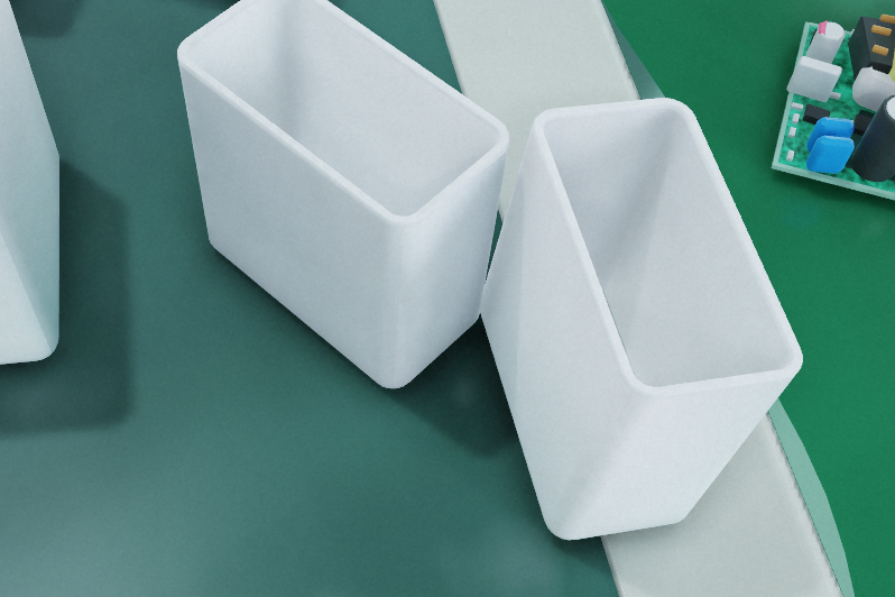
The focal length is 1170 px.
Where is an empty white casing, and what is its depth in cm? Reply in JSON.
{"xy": [368, 224], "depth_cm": 20.0}
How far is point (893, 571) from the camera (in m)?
0.231
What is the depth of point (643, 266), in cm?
23.2
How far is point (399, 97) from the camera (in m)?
0.219
